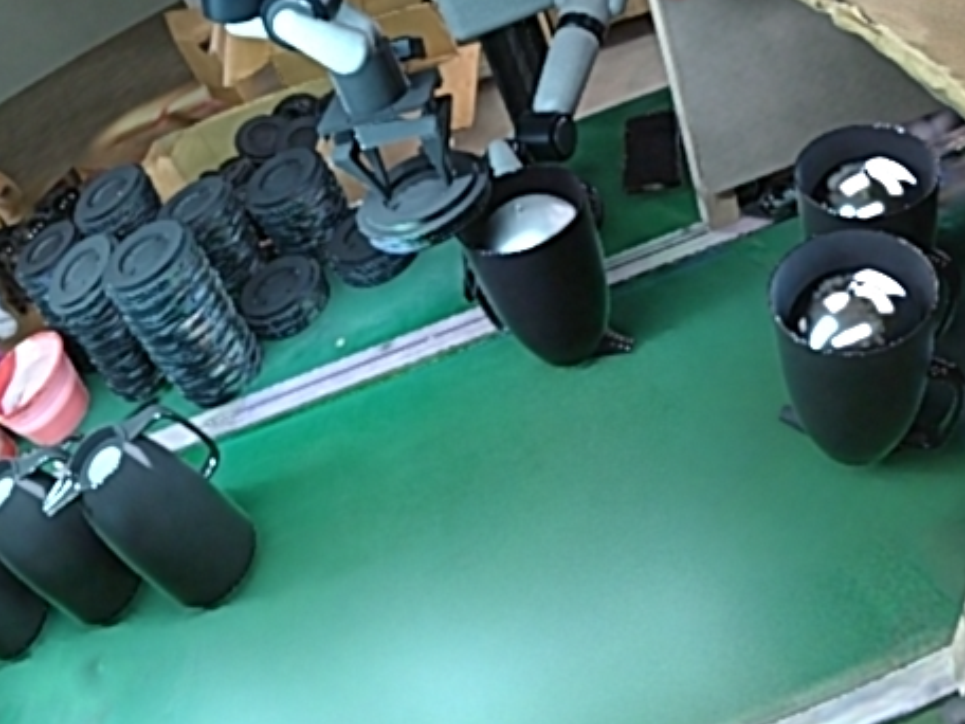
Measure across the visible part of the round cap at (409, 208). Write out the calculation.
Actual size ≈ 12.3 cm
Edges: (364, 231), (487, 169)
Size in the image = √((487 - 364)² + (231 - 169)²) = 138 px
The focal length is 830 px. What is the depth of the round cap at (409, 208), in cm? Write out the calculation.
Distance from the camera = focal length · actual size / size in the image = 830 · 12.3 / 138 = 74.0 cm
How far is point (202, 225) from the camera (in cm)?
101.5
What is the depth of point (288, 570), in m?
0.781
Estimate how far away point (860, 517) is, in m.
0.650
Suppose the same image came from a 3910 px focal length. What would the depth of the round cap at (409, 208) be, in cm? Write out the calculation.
Distance from the camera = focal length · actual size / size in the image = 3910 · 12.3 / 138 = 348.5 cm
